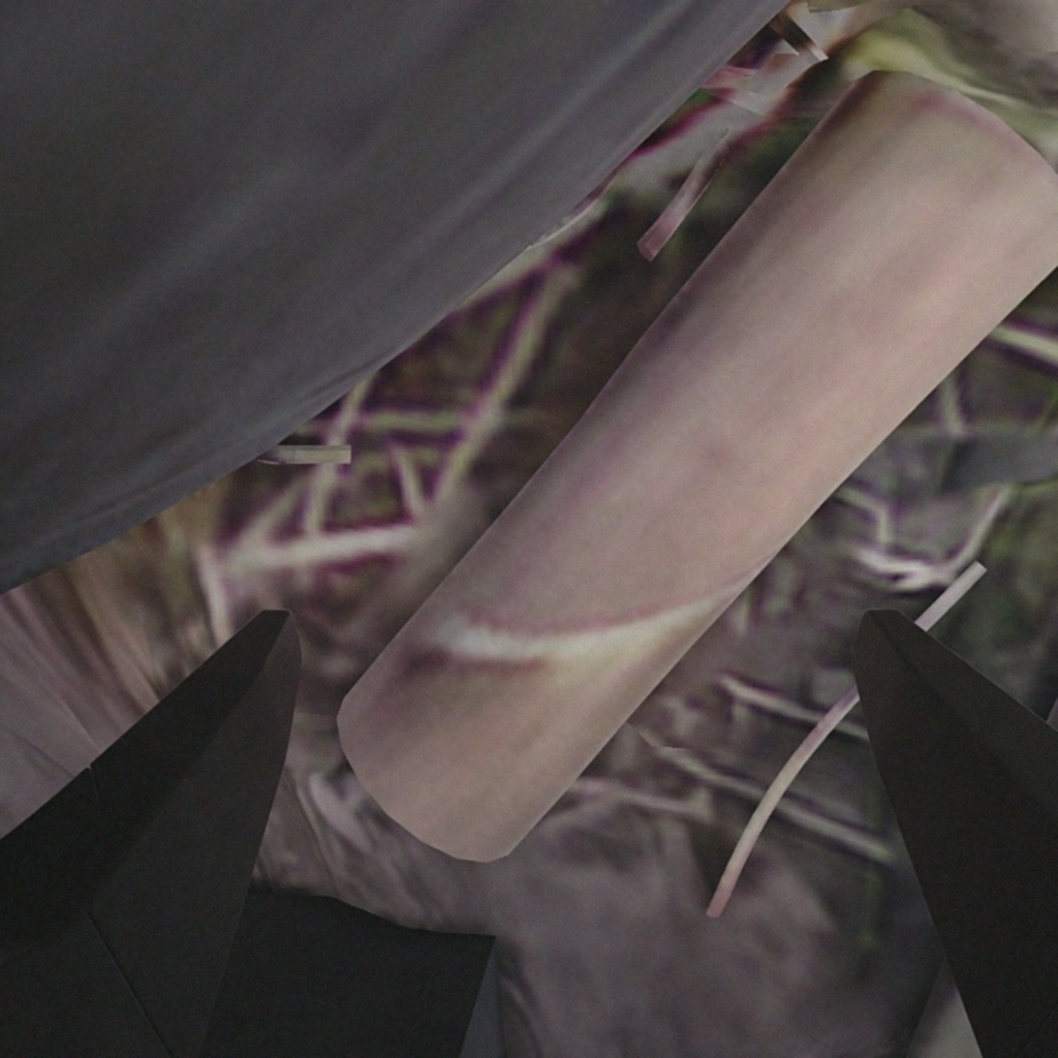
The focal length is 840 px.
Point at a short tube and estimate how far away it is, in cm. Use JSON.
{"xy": [657, 449], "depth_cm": 12.0}
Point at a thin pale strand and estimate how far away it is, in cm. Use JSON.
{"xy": [718, 899], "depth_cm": 16.5}
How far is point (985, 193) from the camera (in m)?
0.105
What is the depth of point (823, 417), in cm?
11.5
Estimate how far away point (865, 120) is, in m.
0.111
